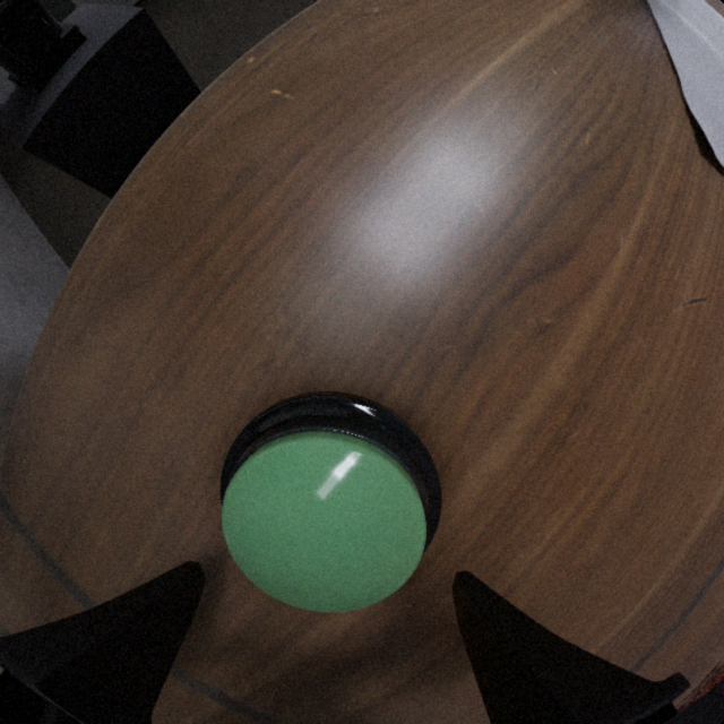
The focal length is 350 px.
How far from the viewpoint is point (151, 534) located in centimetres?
13.9

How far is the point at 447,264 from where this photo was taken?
0.132 m

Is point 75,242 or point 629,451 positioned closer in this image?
point 629,451

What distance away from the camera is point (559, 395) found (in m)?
0.134

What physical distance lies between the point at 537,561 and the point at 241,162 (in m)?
0.232

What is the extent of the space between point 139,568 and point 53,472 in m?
0.075

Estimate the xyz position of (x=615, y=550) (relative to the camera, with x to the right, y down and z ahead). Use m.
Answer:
(0.139, 0.103, 0.137)

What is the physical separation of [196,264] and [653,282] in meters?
0.217

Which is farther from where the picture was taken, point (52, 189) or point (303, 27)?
point (52, 189)

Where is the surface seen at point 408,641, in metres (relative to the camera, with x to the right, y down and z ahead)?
(0.024, 0.145, 0.140)

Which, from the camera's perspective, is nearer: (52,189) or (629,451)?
(629,451)

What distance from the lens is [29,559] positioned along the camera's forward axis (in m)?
0.144

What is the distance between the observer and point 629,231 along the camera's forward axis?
130 mm

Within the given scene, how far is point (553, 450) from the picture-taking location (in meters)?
0.135

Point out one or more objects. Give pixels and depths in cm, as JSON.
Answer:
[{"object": "green button", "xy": [339, 535], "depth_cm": 9.5}]

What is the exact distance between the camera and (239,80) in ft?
0.425

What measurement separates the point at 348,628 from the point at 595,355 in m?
0.175

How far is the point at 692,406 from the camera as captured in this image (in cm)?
13.3
